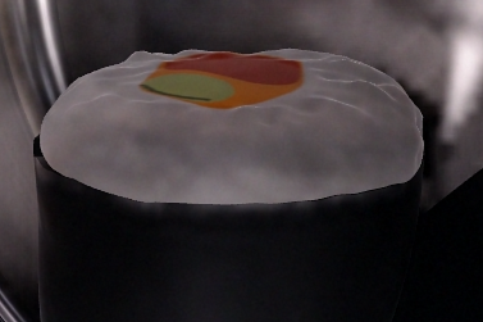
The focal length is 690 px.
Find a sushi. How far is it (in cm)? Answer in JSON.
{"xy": [168, 237], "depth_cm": 5.0}
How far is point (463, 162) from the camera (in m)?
0.069
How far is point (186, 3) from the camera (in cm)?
7.4
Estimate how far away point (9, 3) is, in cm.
8.1
